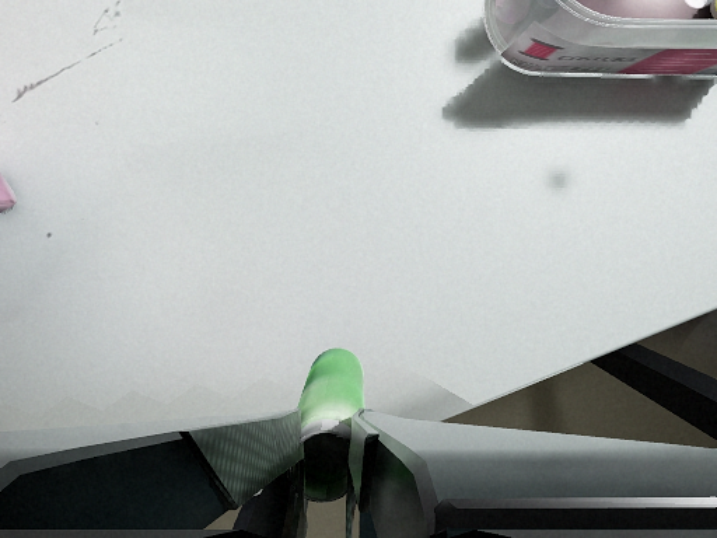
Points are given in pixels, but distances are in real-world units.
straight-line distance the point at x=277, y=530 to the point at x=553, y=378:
109.7 cm
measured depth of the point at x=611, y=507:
1.7 cm
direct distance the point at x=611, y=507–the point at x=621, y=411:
124.4 cm
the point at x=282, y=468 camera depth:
6.7 cm
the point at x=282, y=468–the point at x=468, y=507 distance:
5.7 cm
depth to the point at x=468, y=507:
1.7 cm
